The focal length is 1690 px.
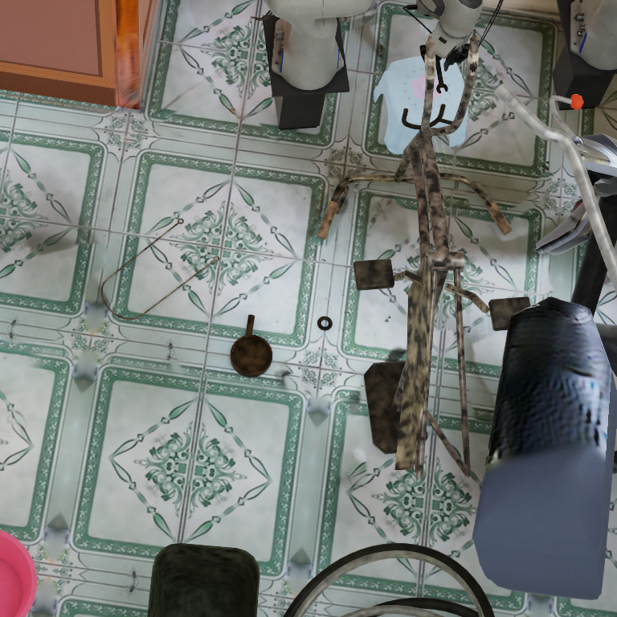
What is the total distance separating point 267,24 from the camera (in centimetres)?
438.5

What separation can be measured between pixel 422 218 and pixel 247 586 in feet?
3.213

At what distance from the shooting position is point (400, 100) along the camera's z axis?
14.856 ft

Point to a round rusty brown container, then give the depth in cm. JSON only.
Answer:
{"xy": [257, 350], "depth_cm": 437.6}

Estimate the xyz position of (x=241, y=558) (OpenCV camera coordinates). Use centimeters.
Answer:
(-15.8, 58.8, 397.1)

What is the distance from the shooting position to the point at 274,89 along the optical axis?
14.151 feet

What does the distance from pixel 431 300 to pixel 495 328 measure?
8.23 inches

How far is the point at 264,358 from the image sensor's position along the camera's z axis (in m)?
4.369

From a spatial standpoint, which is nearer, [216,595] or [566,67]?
[216,595]

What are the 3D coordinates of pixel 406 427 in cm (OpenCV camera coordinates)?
(22.4, 27.2, 384.4)

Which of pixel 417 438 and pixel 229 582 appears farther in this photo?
pixel 229 582

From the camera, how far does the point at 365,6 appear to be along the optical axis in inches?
158.50

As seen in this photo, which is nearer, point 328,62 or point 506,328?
point 506,328

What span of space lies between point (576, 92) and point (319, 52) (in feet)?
2.753

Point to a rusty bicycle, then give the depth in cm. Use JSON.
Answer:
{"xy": [402, 418], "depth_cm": 385.9}

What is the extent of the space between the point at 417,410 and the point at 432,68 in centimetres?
79.1

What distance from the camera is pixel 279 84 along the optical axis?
14.173 ft

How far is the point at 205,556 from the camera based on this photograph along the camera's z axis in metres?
3.979

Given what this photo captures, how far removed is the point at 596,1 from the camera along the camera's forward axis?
4.396 meters
